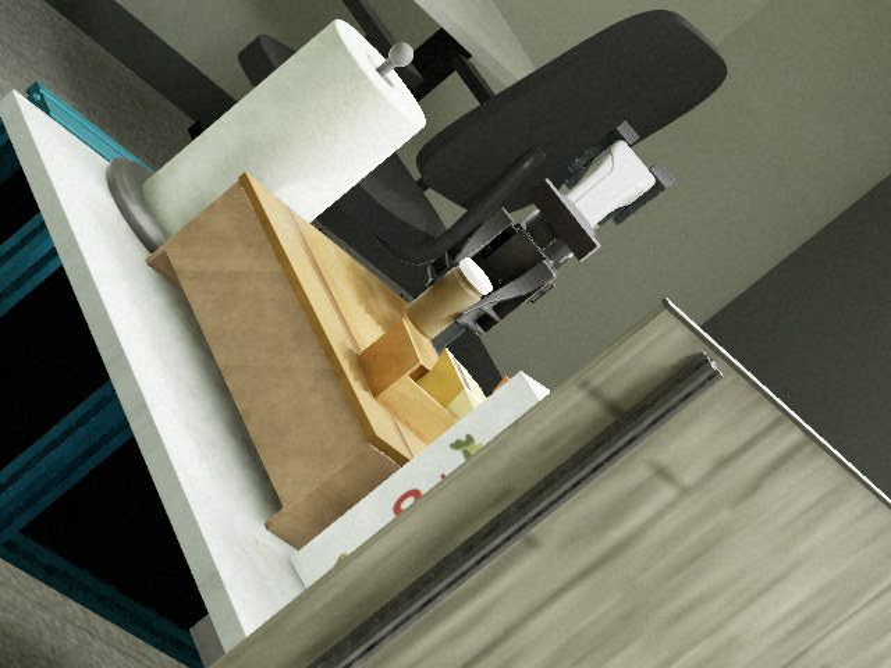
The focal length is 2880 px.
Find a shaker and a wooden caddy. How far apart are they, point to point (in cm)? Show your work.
Shaker: at (450, 290), depth ≈ 290.8 cm
Wooden caddy: at (403, 363), depth ≈ 270.7 cm
Gap in the image plane ≈ 8.5 cm
Depth gap = 290.8 - 270.7 = 20.1 cm
Straight-line distance = √(gap in the image plane² + depth gap²) = √(8.5² + 20.1²) = 21.8 cm
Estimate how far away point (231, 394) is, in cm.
276.2
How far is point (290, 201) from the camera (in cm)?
296.7
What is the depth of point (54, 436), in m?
3.066
